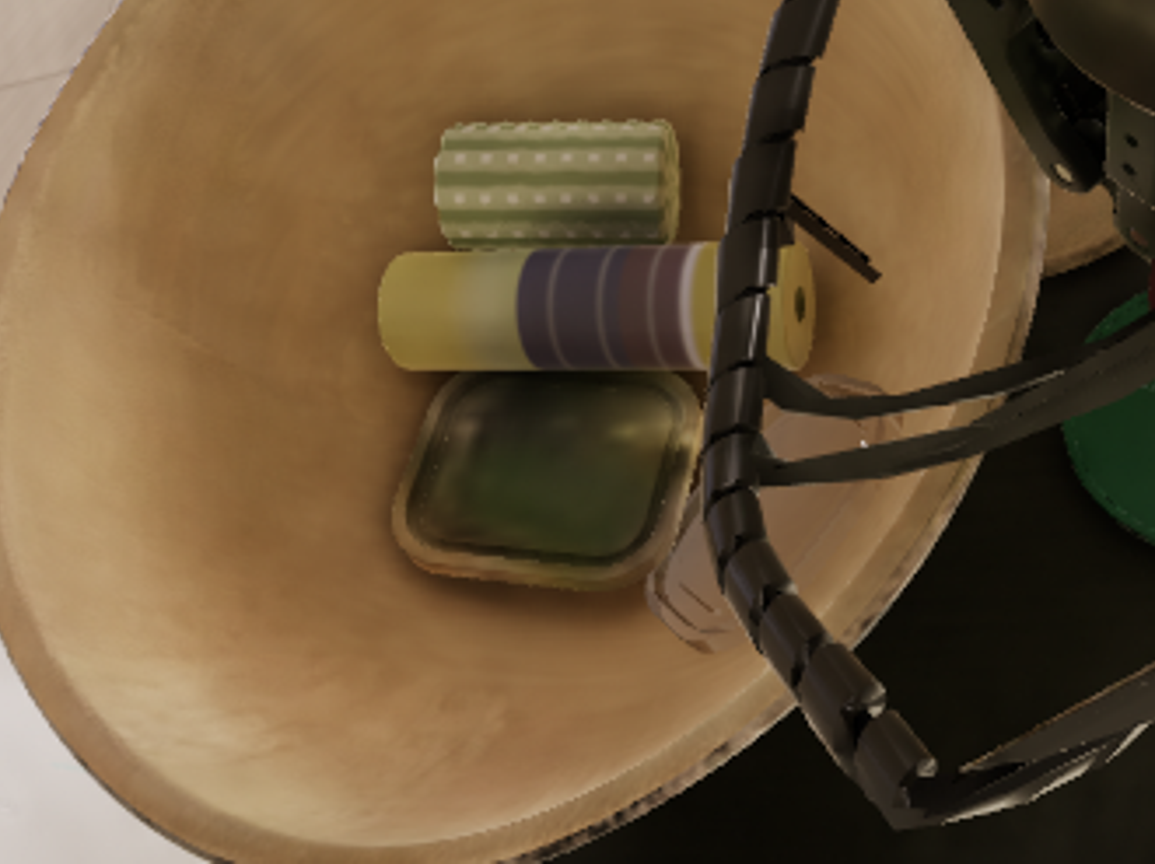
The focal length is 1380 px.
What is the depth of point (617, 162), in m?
0.443
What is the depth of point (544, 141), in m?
0.453
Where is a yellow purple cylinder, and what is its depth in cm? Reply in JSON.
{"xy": [617, 295], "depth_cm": 43.3}
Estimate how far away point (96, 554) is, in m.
0.401
